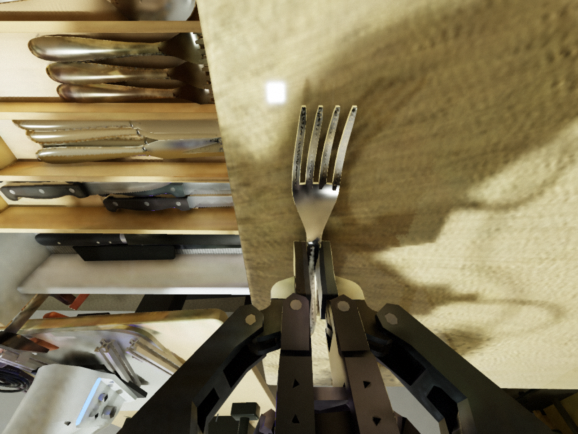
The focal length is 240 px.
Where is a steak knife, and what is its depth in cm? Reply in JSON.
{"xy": [123, 202], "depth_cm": 29.8}
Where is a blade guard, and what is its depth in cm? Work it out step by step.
Position in the image: (167, 251)
Endpoints: (77, 253), (175, 252)
Size in pixels = sqrt((175 - 77)^2 + (253 - 252)^2) = 98 px
Actual size ≈ 14.0 cm
Depth = focal length * actual size / size in pixels = 240 * 14.0 / 98 = 34.3 cm
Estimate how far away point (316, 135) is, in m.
0.095
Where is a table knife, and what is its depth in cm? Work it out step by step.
Position in the image: (174, 148)
Endpoints: (35, 155), (199, 147)
Size in pixels = sqrt((199 - 35)^2 + (155 - 147)^2) = 164 px
Actual size ≈ 16.9 cm
Depth = focal length * actual size / size in pixels = 240 * 16.9 / 164 = 24.7 cm
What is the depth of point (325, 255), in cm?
13.0
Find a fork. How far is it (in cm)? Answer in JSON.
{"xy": [310, 211], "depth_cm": 12.8}
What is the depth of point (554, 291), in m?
0.178
